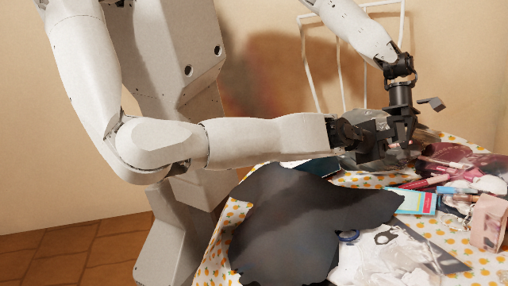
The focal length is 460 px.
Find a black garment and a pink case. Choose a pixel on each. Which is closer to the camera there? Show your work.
Black garment: pixel (298, 219), depth ≈ 108.8 cm
Pink case: pixel (490, 208), depth ≈ 95.4 cm
Comparison: 95.4 < 108.8
Closer to the camera: pink case
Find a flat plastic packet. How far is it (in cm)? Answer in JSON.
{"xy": [448, 264], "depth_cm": 99.5}
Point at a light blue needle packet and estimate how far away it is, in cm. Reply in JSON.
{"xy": [420, 204], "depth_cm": 113.1}
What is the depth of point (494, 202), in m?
0.966
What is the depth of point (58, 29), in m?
0.875
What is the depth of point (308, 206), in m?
1.111
